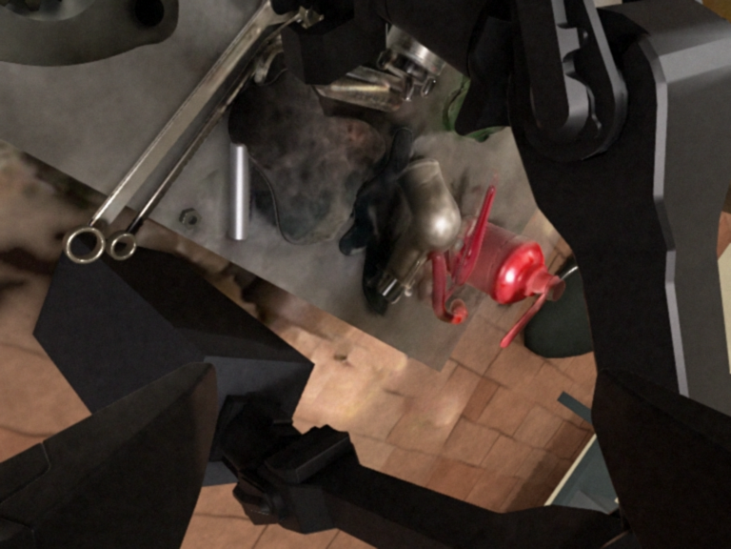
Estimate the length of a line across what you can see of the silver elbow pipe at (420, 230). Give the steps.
Actual span: about 13.2 cm
Opposite edges: (404, 292), (438, 166)
Span in the image = sqrt((438 - 404)^2 + (292 - 166)^2) = 131 px
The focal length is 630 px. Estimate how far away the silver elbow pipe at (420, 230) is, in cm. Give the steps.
Distance = focal length * actual span / span in the image = 630 * 13.2 / 131 = 63.5 cm
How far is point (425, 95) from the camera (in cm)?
57.5
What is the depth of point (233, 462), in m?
0.574
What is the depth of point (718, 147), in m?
0.212
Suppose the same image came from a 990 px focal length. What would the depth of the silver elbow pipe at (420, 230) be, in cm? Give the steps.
Distance = focal length * actual span / span in the image = 990 * 13.2 / 131 = 99.8 cm
